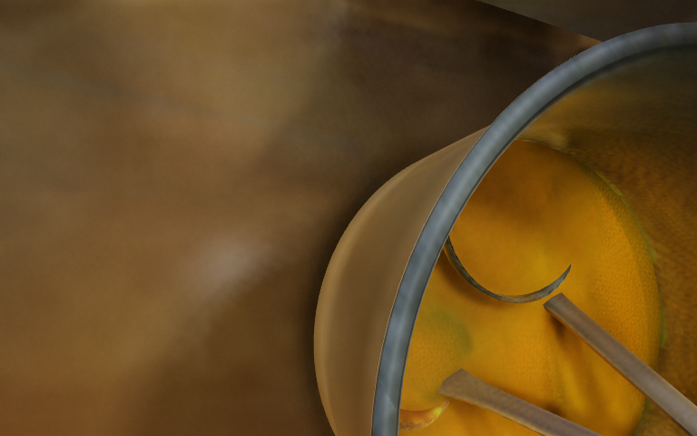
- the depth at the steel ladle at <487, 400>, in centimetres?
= 21.9
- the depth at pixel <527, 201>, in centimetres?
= 23.8
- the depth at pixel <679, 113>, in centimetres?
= 19.2
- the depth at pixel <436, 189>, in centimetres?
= 15.2
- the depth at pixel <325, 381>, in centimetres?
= 20.1
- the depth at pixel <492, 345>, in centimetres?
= 23.3
